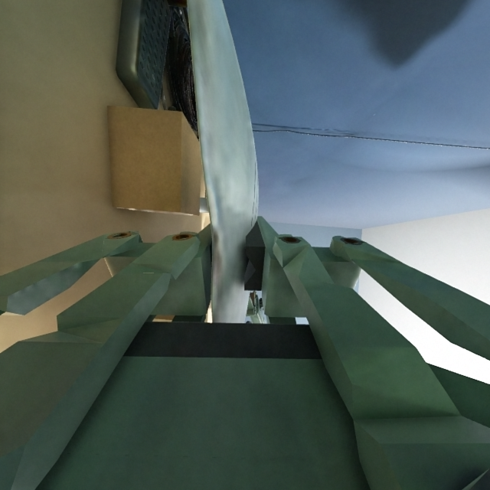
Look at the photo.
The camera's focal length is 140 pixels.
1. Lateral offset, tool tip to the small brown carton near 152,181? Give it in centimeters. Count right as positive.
-9.5
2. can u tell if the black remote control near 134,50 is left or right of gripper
left
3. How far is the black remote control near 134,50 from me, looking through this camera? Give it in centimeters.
14.7
